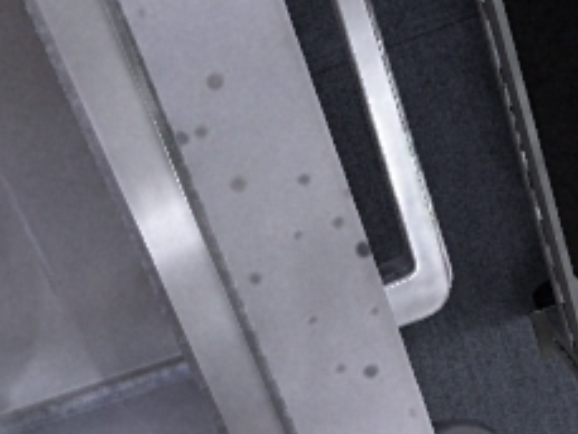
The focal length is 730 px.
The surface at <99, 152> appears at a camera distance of 123 mm.
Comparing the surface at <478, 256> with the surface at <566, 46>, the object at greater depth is the surface at <478, 256>.
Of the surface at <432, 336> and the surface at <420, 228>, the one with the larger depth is the surface at <432, 336>.
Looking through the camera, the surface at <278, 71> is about 123 mm away.
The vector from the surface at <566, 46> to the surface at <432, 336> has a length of 433 mm.
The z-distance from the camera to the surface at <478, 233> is 744 mm.
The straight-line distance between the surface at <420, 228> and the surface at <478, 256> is 509 mm.
